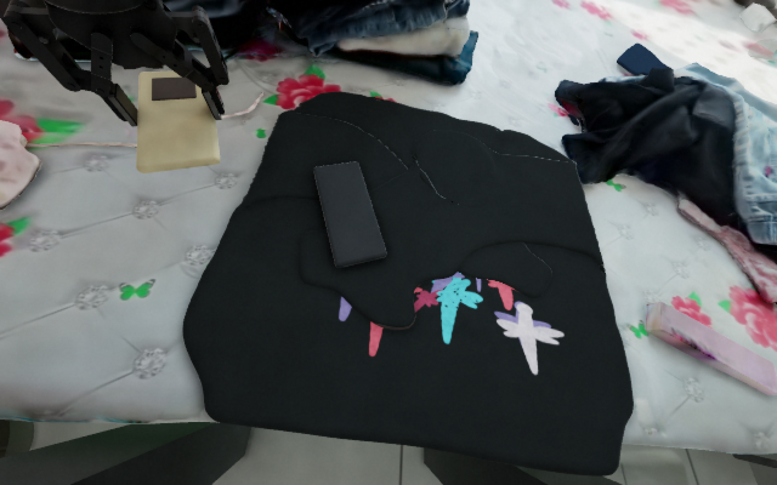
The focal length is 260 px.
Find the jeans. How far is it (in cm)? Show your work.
Pixel: (392, 12)
Endpoints: (290, 30), (468, 10)
Size in the image = sqrt((468 - 290)**2 + (30 - 10)**2) = 179 px
Real size ~ 35.2 cm
Depth = focal length * real size / size in the image = 260 * 35.2 / 179 = 51.1 cm
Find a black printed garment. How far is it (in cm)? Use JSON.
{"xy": [424, 361], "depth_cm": 31.8}
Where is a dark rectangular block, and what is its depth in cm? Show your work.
Pixel: (339, 189)
Endpoints: (324, 218), (372, 207)
Size in the image = sqrt((372 - 324)**2 + (218 - 207)**2) = 49 px
Real size ~ 7.1 cm
Depth = focal length * real size / size in the image = 260 * 7.1 / 49 = 37.7 cm
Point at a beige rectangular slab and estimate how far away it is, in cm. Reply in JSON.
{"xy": [186, 113], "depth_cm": 30.5}
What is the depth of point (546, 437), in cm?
30.5
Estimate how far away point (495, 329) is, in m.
0.35
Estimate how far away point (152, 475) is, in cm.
41.5
